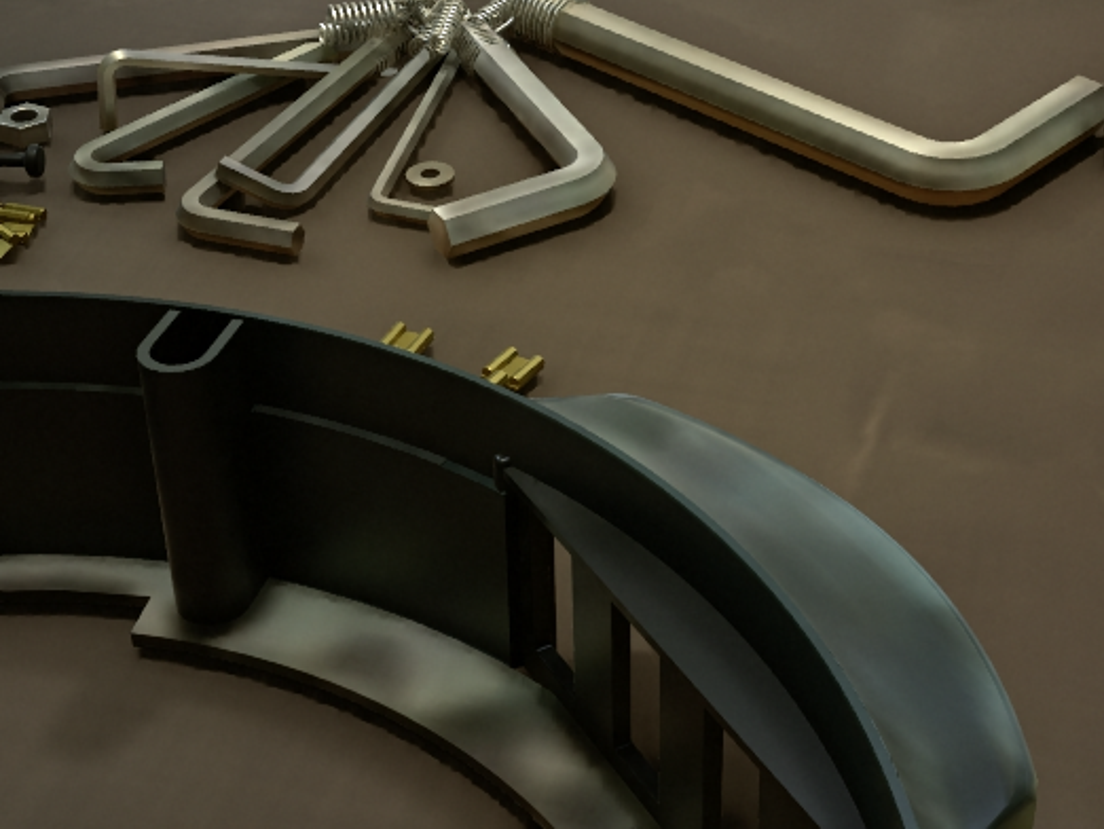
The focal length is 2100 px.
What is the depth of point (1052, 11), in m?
0.449
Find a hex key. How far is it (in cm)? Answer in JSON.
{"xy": [87, 170], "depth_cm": 38.2}
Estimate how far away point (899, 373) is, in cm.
34.0
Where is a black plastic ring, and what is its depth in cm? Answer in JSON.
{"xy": [804, 618], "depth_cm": 21.9}
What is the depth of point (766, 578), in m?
0.224
